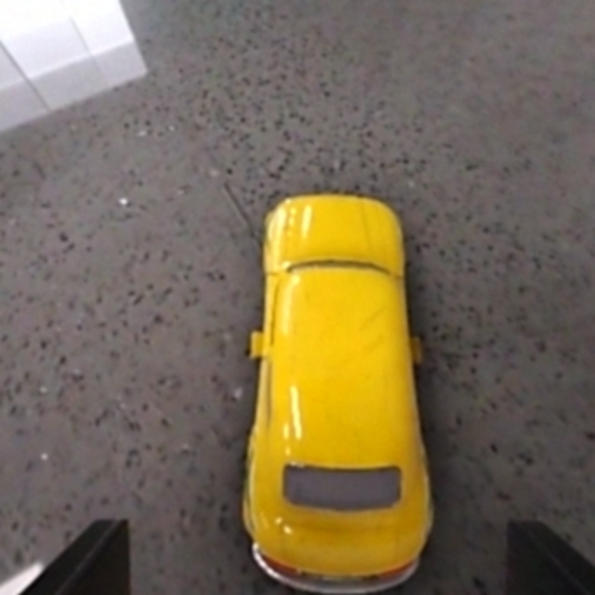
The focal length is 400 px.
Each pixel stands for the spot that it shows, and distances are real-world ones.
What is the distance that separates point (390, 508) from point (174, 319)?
84 millimetres

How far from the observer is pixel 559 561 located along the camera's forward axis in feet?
0.230

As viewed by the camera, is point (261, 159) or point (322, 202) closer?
point (322, 202)

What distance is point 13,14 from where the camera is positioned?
190mm

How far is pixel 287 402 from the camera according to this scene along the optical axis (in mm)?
94

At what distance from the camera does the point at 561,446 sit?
0.127 metres

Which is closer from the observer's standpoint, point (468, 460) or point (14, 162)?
point (468, 460)

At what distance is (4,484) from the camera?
0.125m

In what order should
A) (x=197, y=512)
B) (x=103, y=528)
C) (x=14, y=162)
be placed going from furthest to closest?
1. (x=14, y=162)
2. (x=197, y=512)
3. (x=103, y=528)

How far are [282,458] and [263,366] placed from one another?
0.93 inches

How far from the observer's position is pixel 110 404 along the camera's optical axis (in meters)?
0.131

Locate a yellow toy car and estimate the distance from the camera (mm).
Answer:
(324,254), 116 mm

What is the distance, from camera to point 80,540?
76 millimetres

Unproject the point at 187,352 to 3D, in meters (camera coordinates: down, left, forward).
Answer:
(0.014, 0.036, 0.136)

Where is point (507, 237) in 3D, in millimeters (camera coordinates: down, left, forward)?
(-26, -79, 148)

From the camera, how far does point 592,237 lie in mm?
148

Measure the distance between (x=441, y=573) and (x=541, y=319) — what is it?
81 mm

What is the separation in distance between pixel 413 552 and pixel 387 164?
12.6 centimetres
